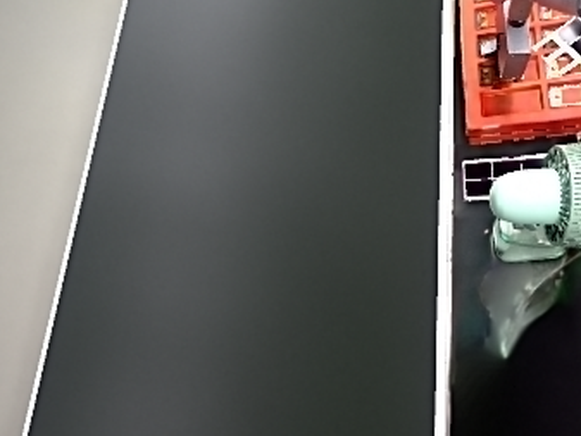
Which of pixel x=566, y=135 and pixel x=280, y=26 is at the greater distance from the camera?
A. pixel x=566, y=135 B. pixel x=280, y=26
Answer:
A. pixel x=566, y=135
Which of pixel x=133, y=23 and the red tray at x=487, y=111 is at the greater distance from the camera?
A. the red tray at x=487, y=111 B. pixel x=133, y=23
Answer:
A. the red tray at x=487, y=111
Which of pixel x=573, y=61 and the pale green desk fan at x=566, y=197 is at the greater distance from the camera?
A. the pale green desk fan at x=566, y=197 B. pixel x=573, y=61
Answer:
B. pixel x=573, y=61
